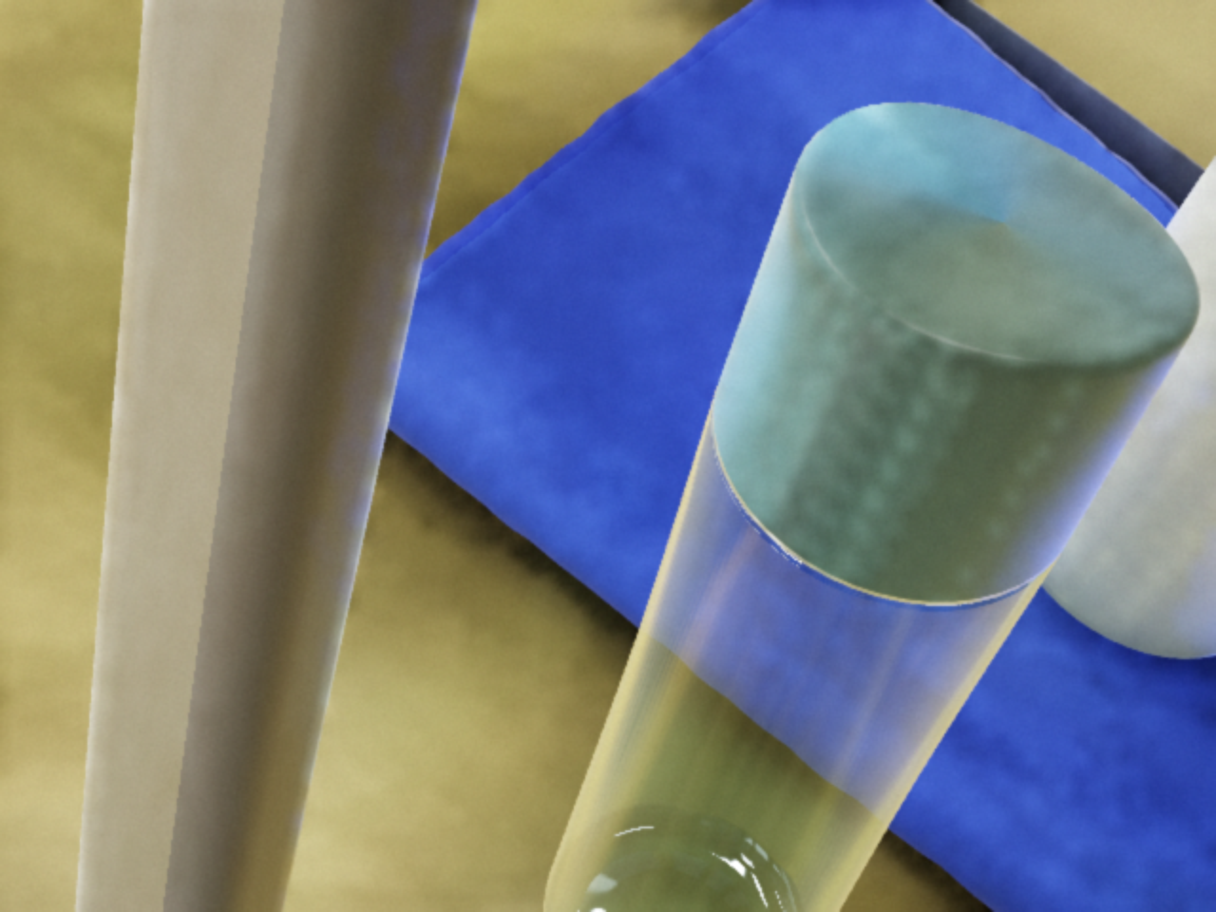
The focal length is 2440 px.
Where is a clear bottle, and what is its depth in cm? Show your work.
Position in the image: (743, 768)
Edges: (629, 655), (913, 783)
Apparent span = sqrt((913 - 629)^2 + (783 - 655)^2) = 312 px
Real span ≈ 3.5 cm
Distance = focal length * real span / apparent span = 2440 * 3.5 / 312 = 27.4 cm
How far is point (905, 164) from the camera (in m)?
0.226
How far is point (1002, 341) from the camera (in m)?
0.210
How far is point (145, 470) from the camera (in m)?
0.162
